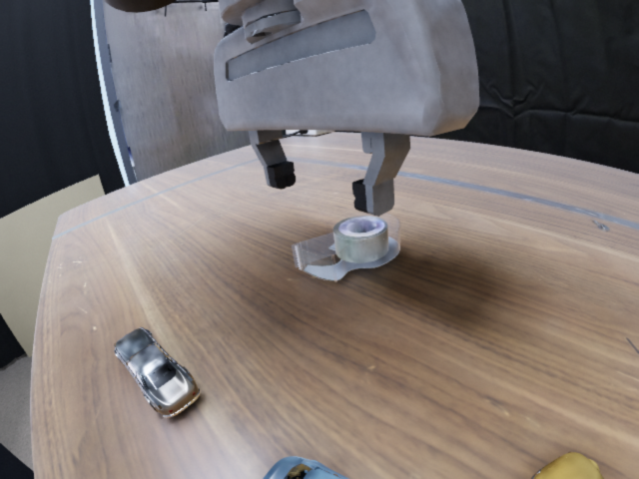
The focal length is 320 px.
**Question:** Is the dark silver toy car @ <175, 387> less than 200 mm from the camera?
**Answer:** yes

**Question:** Tell me if the point at <463, 249> is beyond 200 mm from the camera.
**Answer:** yes

**Question:** How far off is the point at <101, 335> from the dark silver toy car @ <175, 387>? Use a full sentence.
**Answer:** In the real scene, the dark silver toy car @ <175, 387> and the point at <101, 335> are separated by 105 mm, point to point.

